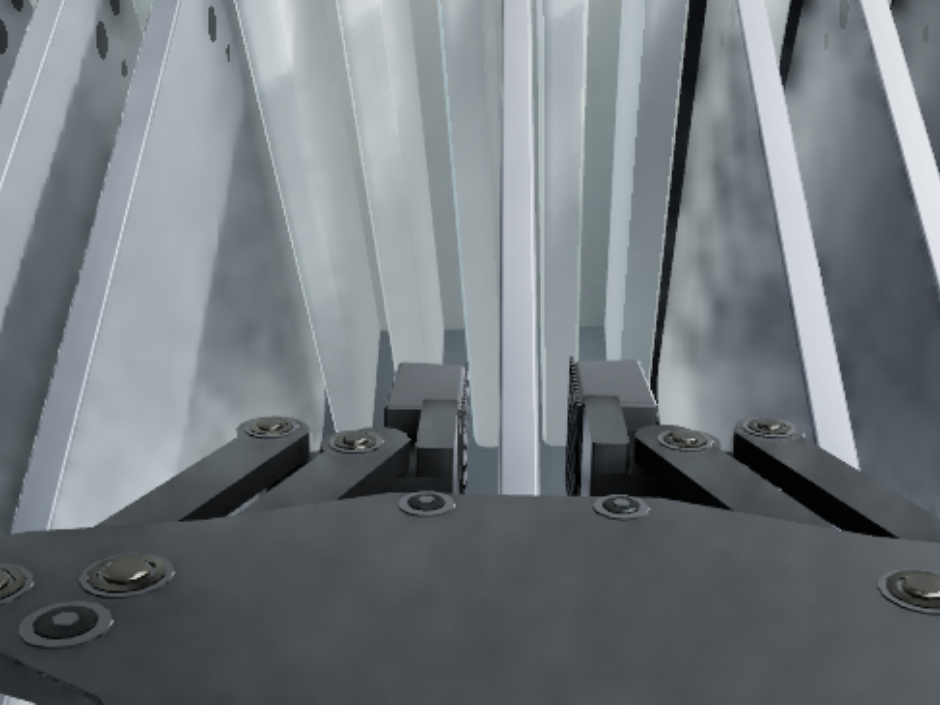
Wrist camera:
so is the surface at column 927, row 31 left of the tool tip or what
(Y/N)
N
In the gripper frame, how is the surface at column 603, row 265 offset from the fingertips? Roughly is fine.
Right 3 cm, down 5 cm and forward 26 cm
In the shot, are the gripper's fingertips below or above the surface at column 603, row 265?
Below
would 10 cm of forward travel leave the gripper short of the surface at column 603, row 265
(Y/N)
Y
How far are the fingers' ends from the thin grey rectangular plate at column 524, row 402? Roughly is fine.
2 cm
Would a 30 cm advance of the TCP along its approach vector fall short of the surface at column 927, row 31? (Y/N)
N
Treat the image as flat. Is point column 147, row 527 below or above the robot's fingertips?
Below
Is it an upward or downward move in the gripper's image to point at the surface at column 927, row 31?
Up
